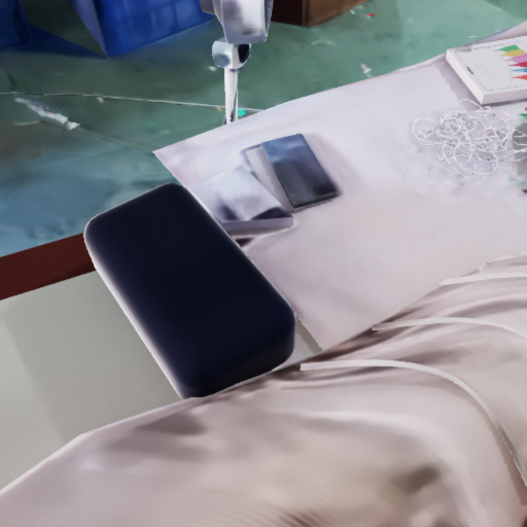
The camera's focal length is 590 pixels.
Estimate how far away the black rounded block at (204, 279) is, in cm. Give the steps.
True size ≈ 15.5 cm
Edge pixels: (133, 326), (244, 253)
Size in the image = √((244 - 133)² + (326 - 253)²) = 133 px
Distance from the camera = focal length × true size / size in the image = 590 × 15.5 / 133 = 68.8 cm
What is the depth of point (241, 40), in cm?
159.3
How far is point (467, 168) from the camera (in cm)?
92.9
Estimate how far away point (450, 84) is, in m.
1.07
